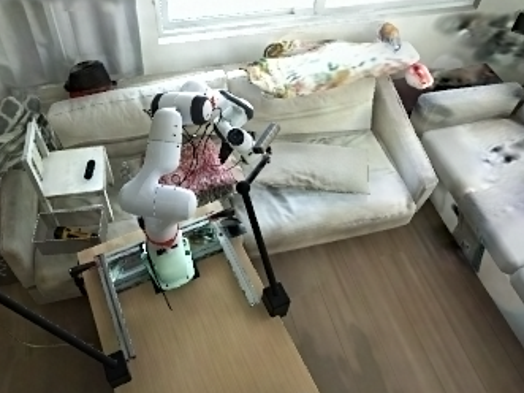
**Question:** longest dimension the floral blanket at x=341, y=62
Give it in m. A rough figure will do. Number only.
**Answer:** 1.0

